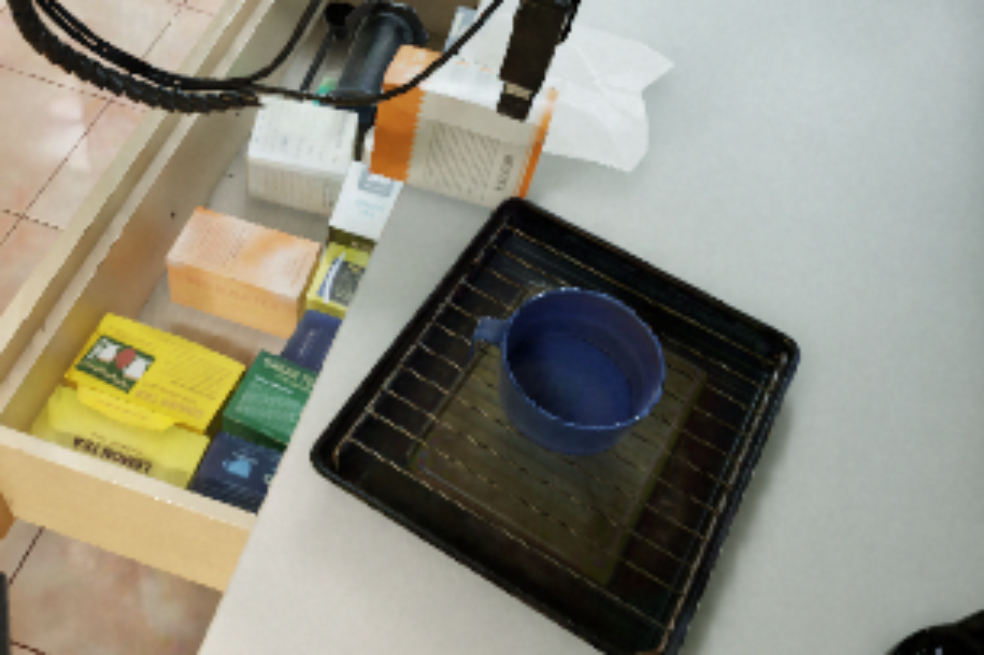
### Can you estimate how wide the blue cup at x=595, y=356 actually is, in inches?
4.4 inches

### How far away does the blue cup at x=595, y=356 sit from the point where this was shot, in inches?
27.1 inches

